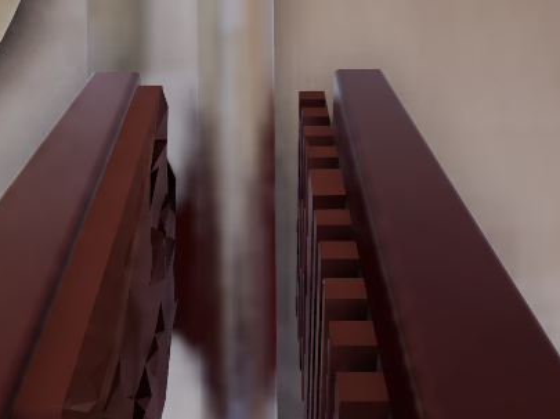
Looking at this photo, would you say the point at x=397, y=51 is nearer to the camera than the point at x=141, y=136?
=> nope
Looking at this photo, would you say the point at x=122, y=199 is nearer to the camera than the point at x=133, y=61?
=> yep
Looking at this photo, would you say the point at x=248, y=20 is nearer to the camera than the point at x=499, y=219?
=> yep
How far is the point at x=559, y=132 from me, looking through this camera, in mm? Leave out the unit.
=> 108
